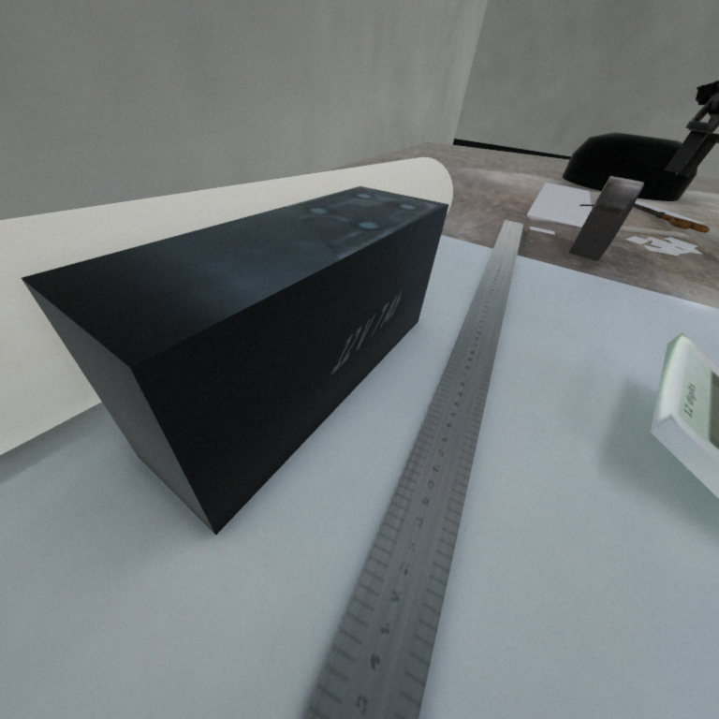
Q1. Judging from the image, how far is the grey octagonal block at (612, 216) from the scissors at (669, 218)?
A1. A string stretched from the grey octagonal block at (612, 216) to the scissors at (669, 218) would measure 481 mm.

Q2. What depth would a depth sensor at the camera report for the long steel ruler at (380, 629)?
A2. Looking through the camera, the long steel ruler at (380, 629) is about 109 mm away.

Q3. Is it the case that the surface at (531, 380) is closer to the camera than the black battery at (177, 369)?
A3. no

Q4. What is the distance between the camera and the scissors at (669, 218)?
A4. The picture puts the scissors at (669, 218) at a depth of 674 mm.

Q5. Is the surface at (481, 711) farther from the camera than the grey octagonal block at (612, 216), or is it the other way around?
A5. For the surface at (481, 711) versus the grey octagonal block at (612, 216), the deeper object is the grey octagonal block at (612, 216).

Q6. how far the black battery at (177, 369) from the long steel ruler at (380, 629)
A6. The long steel ruler at (380, 629) lies at a distance from the black battery at (177, 369) of about 111 mm.

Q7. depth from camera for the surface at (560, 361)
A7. The camera depth at the surface at (560, 361) is 247 mm.

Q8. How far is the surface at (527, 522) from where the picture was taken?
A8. The surface at (527, 522) has a depth from the camera of 147 mm.

